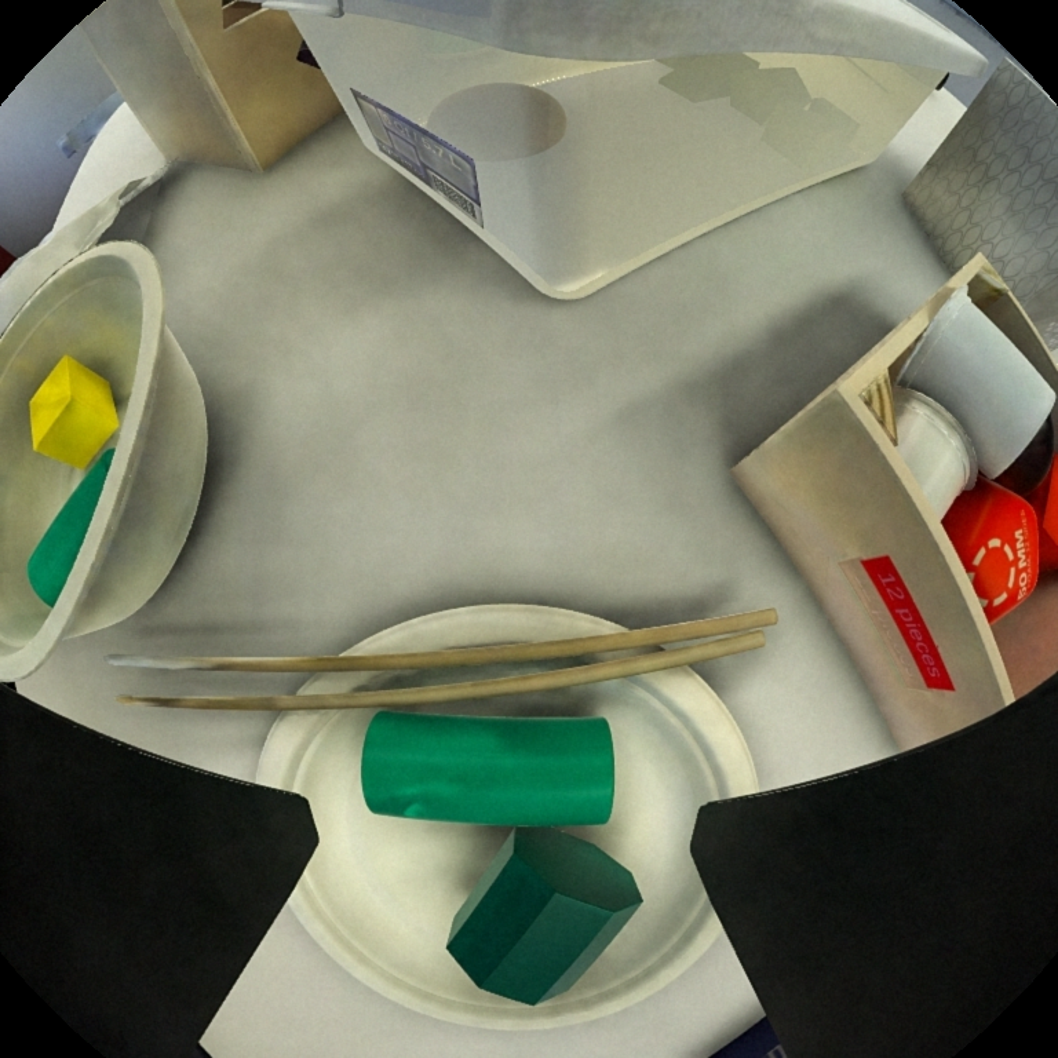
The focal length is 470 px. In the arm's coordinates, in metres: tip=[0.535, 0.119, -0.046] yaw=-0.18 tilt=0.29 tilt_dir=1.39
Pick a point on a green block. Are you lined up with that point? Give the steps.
Green block: at (496, 934)
Where the gripper would land: (507, 784)
Gap right in the image ≈ -0.004 m
Gap up in the image ≈ -0.041 m
Image right, in the arm's axes = (cos(yaw), sin(yaw)) = (cos(-0.18), sin(-0.18)) = (0.984, -0.179)
Image up, in the arm's axes = (-sin(yaw), cos(yaw)) = (0.179, 0.984)
Move = gap right * image right + gap up * image up = -0.004 * (0.984, -0.179) + (-0.041) * (0.179, 0.984) = (-0.011, -0.040) m
Goal = tip + move = (0.535, 0.119) + (-0.011, -0.040) = (0.524, 0.079) m
Length of the move = sqrt((-0.011)^2 + (-0.040)^2) = 0.041 m
Lined up (within 0.02 m)? 0.041 >= 0.02, so no
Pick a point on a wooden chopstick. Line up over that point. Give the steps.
Wooden chopstick: at (259, 703)
Where the gripper would land: (507, 784)
Gap right in the image ≈ -0.068 m
Gap up in the image ≈ 0.013 m
Image right, in the arm's axes = (cos(yaw), sin(yaw)) = (cos(-0.18), sin(-0.18)) = (0.984, -0.179)
Image up, in the arm's axes = (-sin(yaw), cos(yaw)) = (0.179, 0.984)
Move = gap right * image right + gap up * image up = -0.068 * (0.984, -0.179) + 0.013 * (0.179, 0.984) = (-0.065, 0.025) m
Goal = tip + move = (0.535, 0.119) + (-0.065, 0.025) = (0.470, 0.144) m
Length of the move = sqrt((-0.065)^2 + 0.025^2) = 0.070 m
Lined up before the move (within 0.02 m)? 0.070 >= 0.02, so no
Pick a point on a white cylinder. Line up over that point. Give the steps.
White cylinder: at (996, 397)
Where the gripper would land: (507, 784)
Gap right in the image ≈ 0.130 m
Gap up in the image ≈ 0.088 m
Image right, in the arm's axes = (cos(yaw), sin(yaw)) = (cos(-0.18), sin(-0.18)) = (0.984, -0.179)
Image up, in the arm's axes = (-sin(yaw), cos(yaw)) = (0.179, 0.984)
Move = gap right * image right + gap up * image up = 0.130 * (0.984, -0.179) + 0.088 * (0.179, 0.984) = (0.144, 0.063) m
Goal = tip + move = (0.535, 0.119) + (0.144, 0.063) = (0.679, 0.182) m
Length of the move = sqrt(0.144^2 + 0.063^2) = 0.157 m
Lined up before the move (within 0.02 m)? 0.157 >= 0.02, so no
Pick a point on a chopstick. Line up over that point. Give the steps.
Chopstick: at (715, 630)
Where the gripper would land: (507, 784)
Gap right in the image ≈ 0.053 m
Gap up in the image ≈ 0.034 m
Image right, in the arm's axes = (cos(yaw), sin(yaw)) = (cos(-0.18), sin(-0.18)) = (0.984, -0.179)
Image up, in the arm's axes = (-sin(yaw), cos(yaw)) = (0.179, 0.984)
Move = gap right * image right + gap up * image up = 0.053 * (0.984, -0.179) + 0.034 * (0.179, 0.984) = (0.058, 0.024) m
Goal = tip + move = (0.535, 0.119) + (0.058, 0.024) = (0.593, 0.143) m
Length of the move = sqrt(0.058^2 + 0.024^2) = 0.063 m
Lined up before the move (within 0.02 m)? 0.063 >= 0.02, so no
